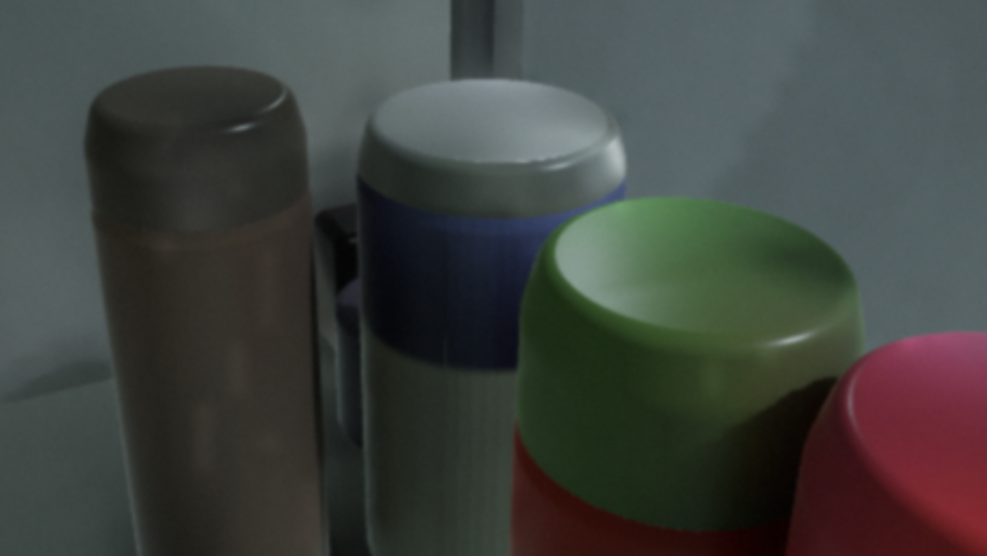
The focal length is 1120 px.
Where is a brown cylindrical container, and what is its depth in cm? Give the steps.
Pixel: (214, 439)
Edge pixels: (111, 357), (318, 342)
Size in the image = sqrt((318 - 111)**2 + (357 - 342)**2) = 208 px
Physical size ~ 3.7 cm
Depth = focal length * physical size / size in the image = 1120 * 3.7 / 208 = 19.9 cm
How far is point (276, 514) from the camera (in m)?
0.217
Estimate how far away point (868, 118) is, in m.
0.414
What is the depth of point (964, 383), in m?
0.112
